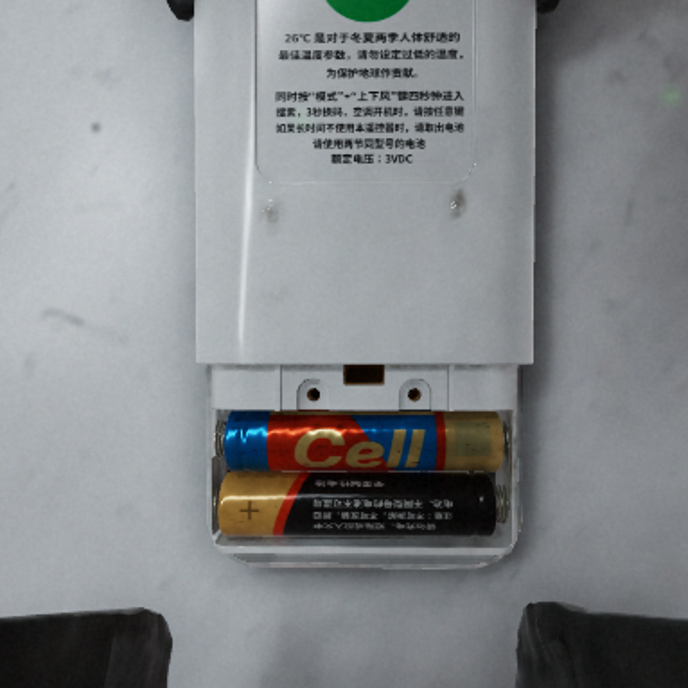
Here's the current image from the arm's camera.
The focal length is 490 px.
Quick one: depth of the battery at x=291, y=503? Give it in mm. 76
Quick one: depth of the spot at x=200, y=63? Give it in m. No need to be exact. 0.08
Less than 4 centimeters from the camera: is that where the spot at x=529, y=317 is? no
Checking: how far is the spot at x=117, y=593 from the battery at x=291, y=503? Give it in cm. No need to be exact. 4
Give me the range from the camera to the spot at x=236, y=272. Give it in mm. 74
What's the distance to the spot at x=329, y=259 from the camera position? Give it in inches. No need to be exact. 3
